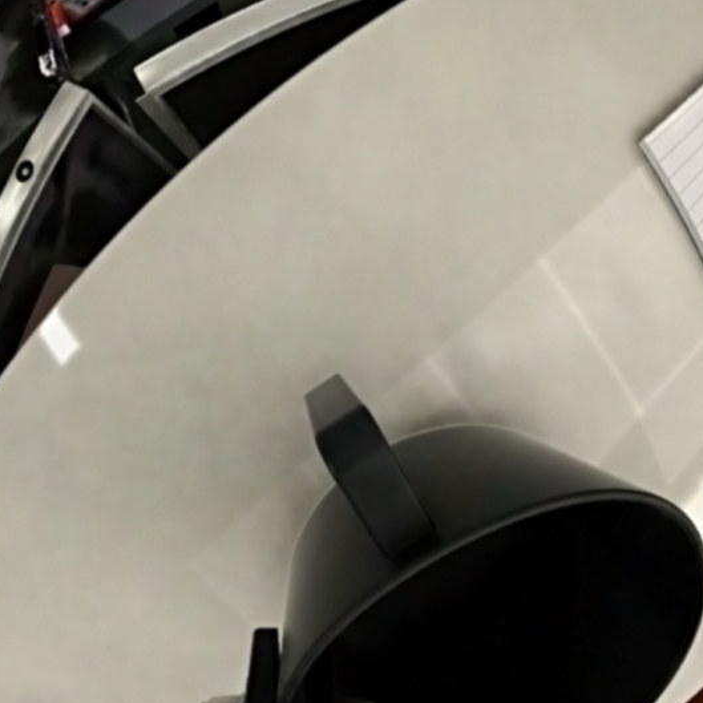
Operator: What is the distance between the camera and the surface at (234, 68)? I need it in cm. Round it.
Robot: 27
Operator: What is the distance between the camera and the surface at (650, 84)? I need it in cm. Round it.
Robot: 17
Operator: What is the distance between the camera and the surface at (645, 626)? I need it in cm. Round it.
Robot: 12
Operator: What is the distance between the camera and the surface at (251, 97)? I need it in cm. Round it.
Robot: 32
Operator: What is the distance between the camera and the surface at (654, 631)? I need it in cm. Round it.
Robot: 12
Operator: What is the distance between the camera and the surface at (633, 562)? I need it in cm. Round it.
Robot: 13
